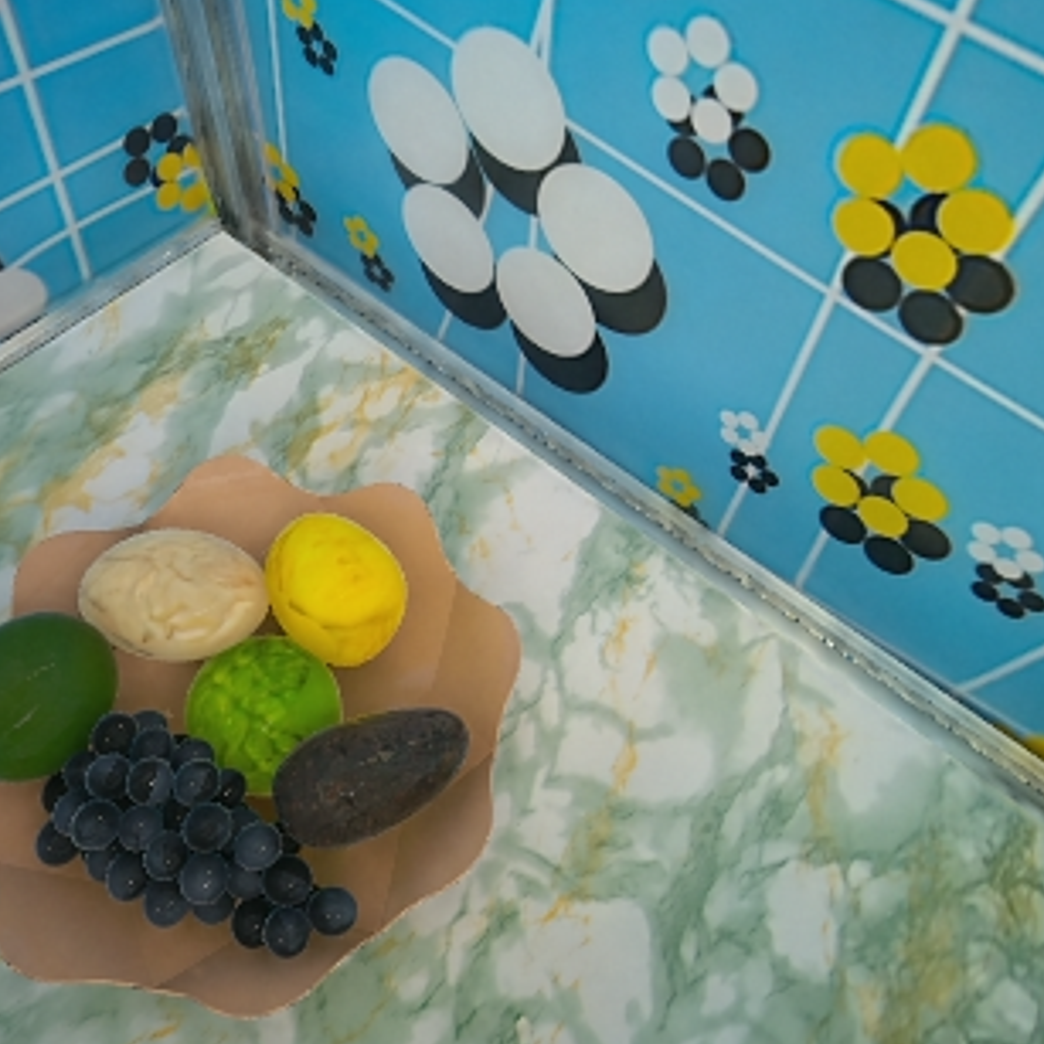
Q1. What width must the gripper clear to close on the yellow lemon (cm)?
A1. 7.3 centimeters

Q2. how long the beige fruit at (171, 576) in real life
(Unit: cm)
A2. 8.5 centimeters

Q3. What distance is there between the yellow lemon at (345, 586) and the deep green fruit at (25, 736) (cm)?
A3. 14.0 centimeters

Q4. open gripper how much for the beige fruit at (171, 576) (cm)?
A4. 5.9 centimeters

